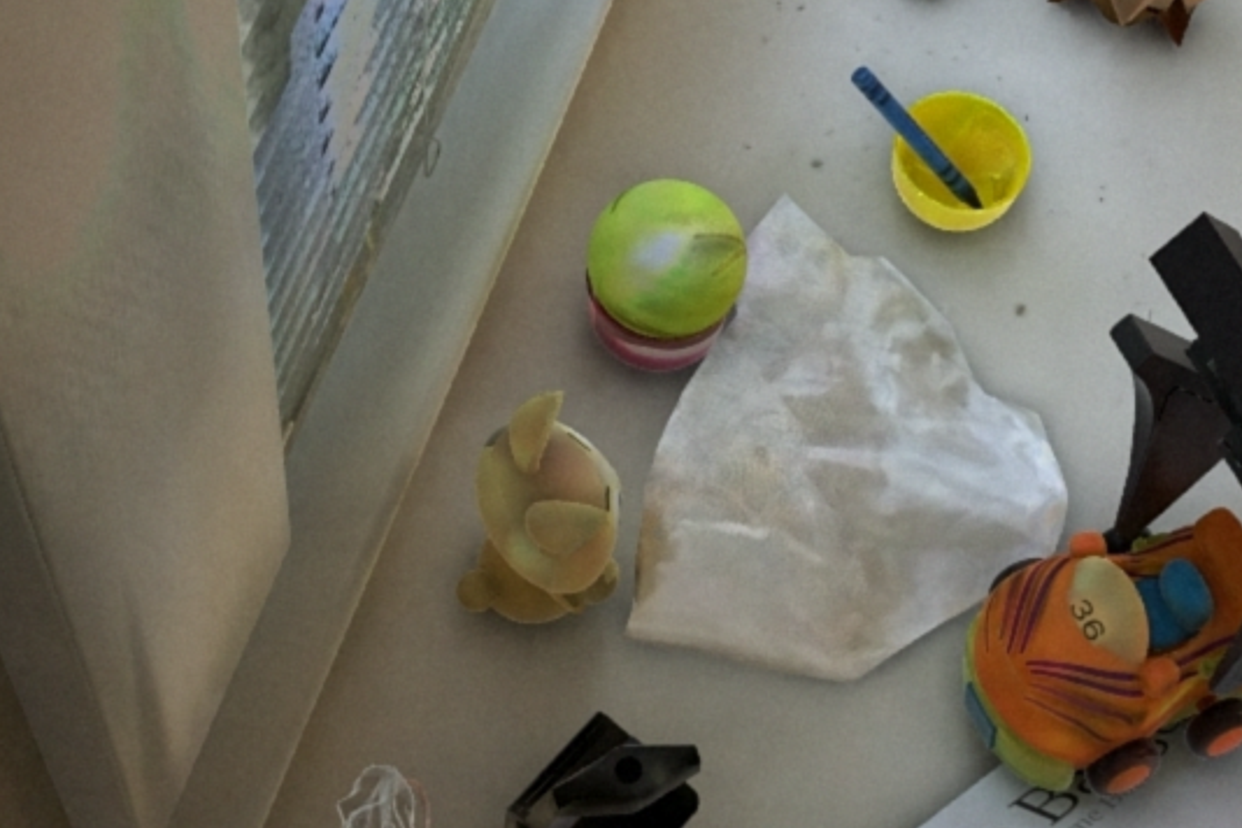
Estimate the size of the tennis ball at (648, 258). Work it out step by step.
True span ≈ 6.1 cm
Edge pixels: (586, 258), (746, 258)
Span in the image = 746 - 586 = 160 px
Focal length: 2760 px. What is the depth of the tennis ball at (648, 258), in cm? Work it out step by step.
Depth = focal length × true span / span in the image = 2760 × 6.1 / 160 = 105.2 cm
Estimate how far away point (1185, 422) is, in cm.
102.1
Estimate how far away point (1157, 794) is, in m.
1.066
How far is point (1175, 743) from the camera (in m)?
1.076
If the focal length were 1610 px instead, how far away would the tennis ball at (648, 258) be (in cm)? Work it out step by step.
Depth = focal length × true span / span in the image = 1610 × 6.1 / 160 = 61.4 cm
